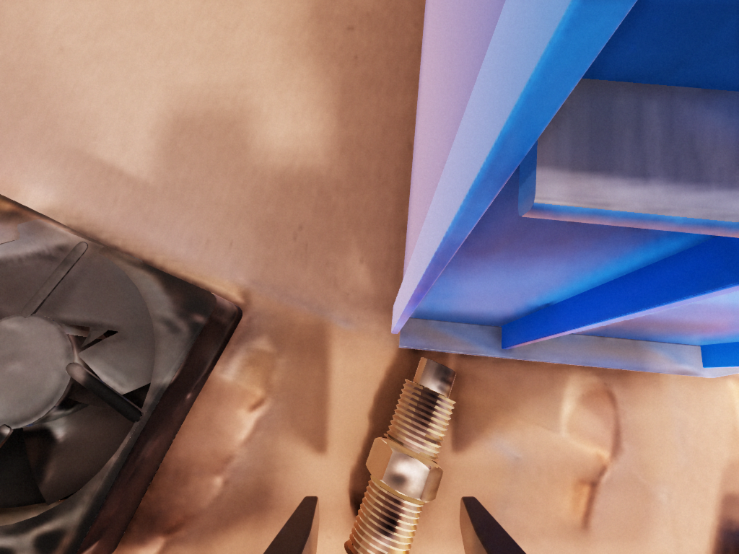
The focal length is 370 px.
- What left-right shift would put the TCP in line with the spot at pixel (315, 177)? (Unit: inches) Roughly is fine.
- left 1 inch
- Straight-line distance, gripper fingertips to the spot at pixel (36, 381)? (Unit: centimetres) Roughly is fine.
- about 12 centimetres
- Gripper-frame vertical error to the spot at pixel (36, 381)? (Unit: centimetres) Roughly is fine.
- up 4 centimetres
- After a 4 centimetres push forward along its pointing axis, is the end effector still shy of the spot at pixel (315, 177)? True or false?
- true
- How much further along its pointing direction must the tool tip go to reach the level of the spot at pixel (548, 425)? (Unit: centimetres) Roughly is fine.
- about 2 centimetres
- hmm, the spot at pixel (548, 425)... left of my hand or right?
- right
